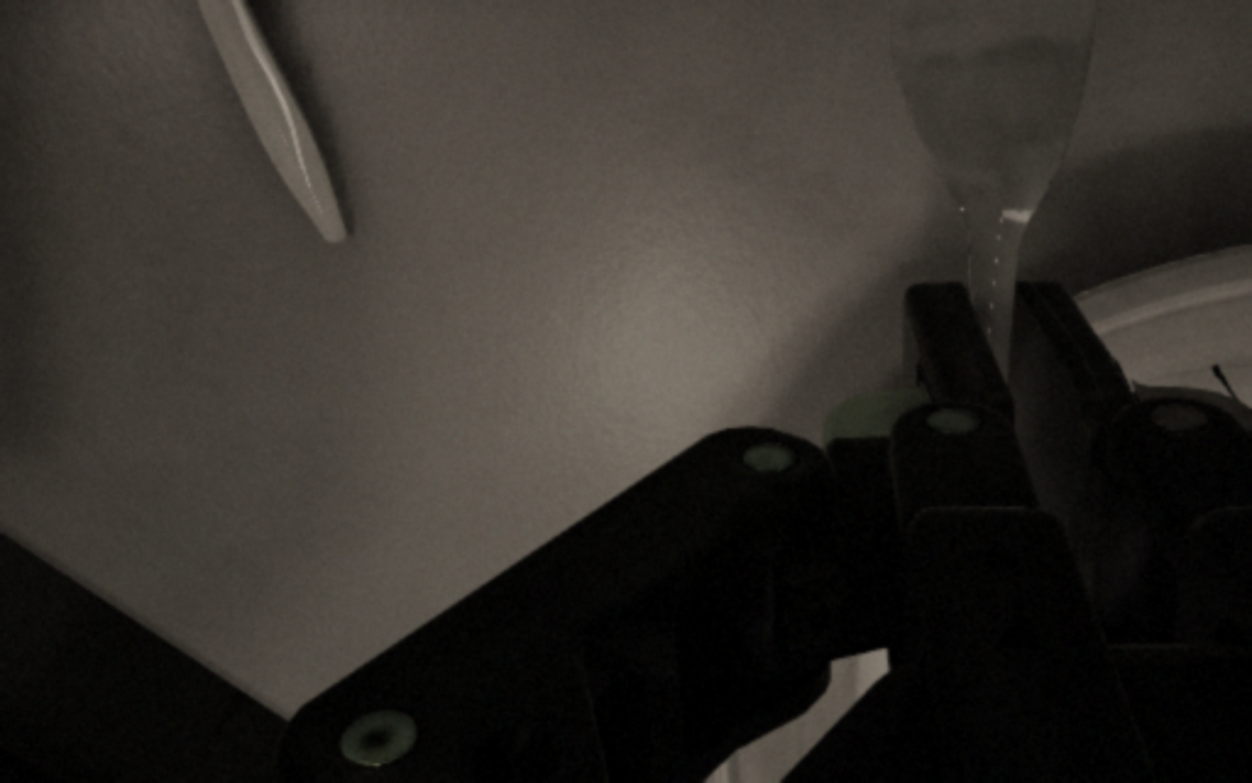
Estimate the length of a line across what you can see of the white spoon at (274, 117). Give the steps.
Actual size ≈ 1.0 cm
Edges: (254, 128), (300, 105)
Size in pixels = √((300 - 254)² + (128 - 105)²) = 51 px
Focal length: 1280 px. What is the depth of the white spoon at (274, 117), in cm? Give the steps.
Depth = focal length × actual size / size in pixels = 1280 × 1.0 / 51 = 25.1 cm
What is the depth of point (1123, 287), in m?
0.215
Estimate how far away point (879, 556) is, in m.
0.121
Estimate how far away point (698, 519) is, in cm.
11.1
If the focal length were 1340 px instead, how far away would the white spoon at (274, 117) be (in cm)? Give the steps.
Depth = focal length × actual size / size in pixels = 1340 × 1.0 / 51 = 26.3 cm
